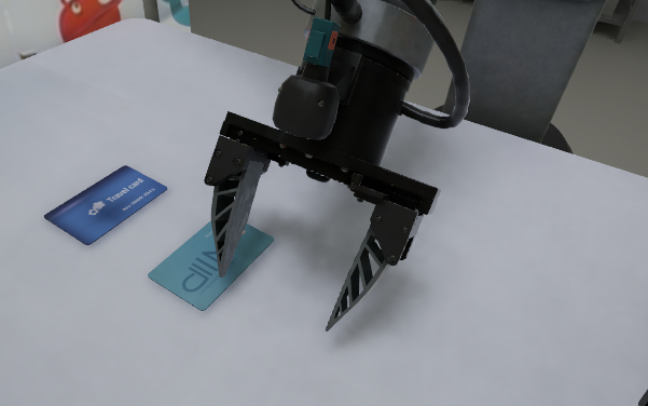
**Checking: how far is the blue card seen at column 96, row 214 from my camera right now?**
390mm

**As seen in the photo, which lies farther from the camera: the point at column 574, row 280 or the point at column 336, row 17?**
The point at column 574, row 280

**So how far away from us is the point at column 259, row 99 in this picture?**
551mm

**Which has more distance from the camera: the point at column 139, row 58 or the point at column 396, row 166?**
The point at column 139, row 58

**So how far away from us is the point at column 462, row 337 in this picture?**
340mm

